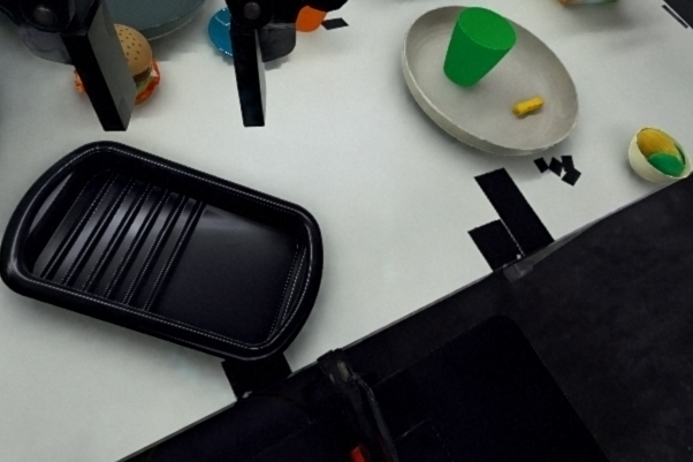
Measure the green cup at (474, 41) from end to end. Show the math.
Physical size ≈ 9.8 cm
Endpoints: (444, 72), (500, 16)
Size in pixels = √((500 − 444)² + (72 − 16)²) = 79 px
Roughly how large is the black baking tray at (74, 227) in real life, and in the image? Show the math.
Physical size ≈ 25.7 cm
Endpoints: (18, 202), (316, 296)
Size in pixels = √((316 − 18)² + (296 − 202)²) = 312 px
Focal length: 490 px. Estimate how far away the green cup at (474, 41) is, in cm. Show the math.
Distance from the camera = focal length × physical size ÷ size in pixels = 490 × 9.8 ÷ 79 = 60.8 cm
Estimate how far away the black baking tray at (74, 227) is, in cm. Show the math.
Distance from the camera = focal length × physical size ÷ size in pixels = 490 × 25.7 ÷ 312 = 40.4 cm
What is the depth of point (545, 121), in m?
0.671
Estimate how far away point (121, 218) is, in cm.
44.9
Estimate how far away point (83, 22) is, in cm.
13.6
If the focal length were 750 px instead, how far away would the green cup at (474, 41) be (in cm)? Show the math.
Distance from the camera = focal length × physical size ÷ size in pixels = 750 × 9.8 ÷ 79 = 93.0 cm
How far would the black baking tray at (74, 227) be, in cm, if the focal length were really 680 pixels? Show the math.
Distance from the camera = focal length × physical size ÷ size in pixels = 680 × 25.7 ÷ 312 = 56.0 cm
